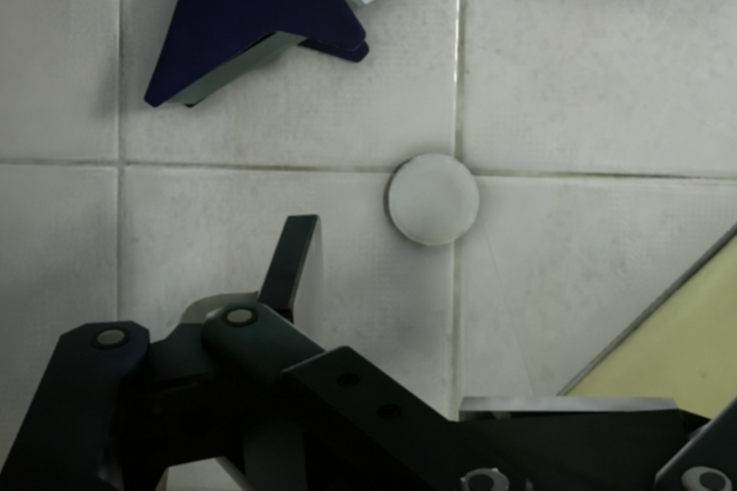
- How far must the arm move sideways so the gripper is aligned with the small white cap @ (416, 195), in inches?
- 1.1 inches left, approximately.
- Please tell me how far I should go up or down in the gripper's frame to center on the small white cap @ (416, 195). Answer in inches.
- Move the gripper 1.6 inches down.
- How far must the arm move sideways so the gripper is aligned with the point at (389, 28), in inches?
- 1.5 inches left, approximately.
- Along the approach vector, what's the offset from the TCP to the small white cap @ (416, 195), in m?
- About 0.107 metres.
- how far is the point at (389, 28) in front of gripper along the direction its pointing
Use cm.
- It's 12.9 centimetres.
